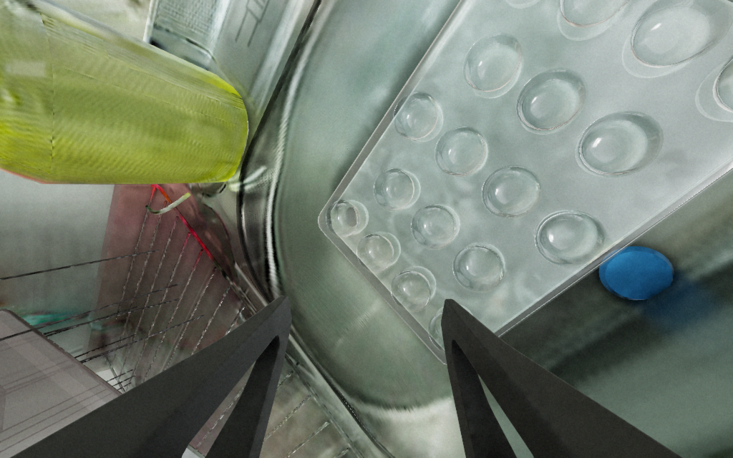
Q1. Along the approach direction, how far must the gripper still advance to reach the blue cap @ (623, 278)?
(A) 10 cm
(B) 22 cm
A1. A

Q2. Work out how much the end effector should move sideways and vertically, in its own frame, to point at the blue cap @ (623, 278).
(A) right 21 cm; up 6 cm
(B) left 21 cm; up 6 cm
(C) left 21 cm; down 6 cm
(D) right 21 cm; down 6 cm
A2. D

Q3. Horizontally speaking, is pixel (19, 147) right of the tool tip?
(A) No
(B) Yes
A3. A

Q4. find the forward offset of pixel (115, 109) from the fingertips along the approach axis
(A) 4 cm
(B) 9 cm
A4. B

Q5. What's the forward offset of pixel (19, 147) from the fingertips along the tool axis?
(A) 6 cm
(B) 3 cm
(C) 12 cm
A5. A

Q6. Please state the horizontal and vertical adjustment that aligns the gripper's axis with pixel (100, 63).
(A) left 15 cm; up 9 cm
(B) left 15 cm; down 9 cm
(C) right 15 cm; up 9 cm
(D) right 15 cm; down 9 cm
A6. A

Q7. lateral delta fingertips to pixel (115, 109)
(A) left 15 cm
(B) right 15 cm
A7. A

